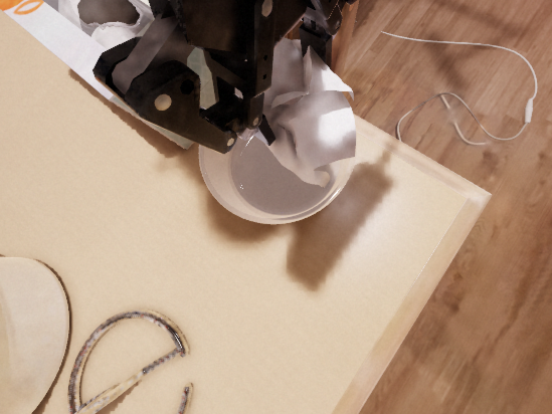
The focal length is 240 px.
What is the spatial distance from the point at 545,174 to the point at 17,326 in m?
1.506

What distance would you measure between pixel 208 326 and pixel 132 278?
10.8 cm

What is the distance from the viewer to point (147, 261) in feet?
1.001

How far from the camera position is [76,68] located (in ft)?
0.683

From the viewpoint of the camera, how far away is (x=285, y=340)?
0.265 meters

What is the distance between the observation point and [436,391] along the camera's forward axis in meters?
0.894

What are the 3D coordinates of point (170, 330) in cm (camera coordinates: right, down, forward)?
(-10.8, 12.4, 28.0)

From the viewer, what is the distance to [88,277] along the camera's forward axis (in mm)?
317

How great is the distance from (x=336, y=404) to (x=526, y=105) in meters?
1.382

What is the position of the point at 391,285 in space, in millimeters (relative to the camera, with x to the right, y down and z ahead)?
(122, 77, 248)

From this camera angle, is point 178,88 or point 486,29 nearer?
point 178,88

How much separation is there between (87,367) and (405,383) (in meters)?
1.024

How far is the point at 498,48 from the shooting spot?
3.105 ft

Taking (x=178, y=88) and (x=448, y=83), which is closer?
(x=178, y=88)

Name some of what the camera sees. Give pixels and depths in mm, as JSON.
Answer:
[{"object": "white lidded container", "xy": [16, 346], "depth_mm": 257}]

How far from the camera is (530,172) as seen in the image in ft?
2.894

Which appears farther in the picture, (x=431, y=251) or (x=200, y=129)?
(x=431, y=251)

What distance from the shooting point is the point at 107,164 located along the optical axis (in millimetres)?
333
